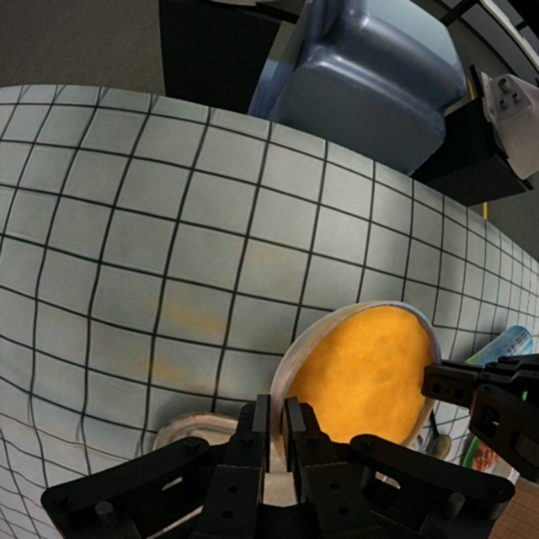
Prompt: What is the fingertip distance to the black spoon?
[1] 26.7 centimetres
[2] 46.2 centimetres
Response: 1

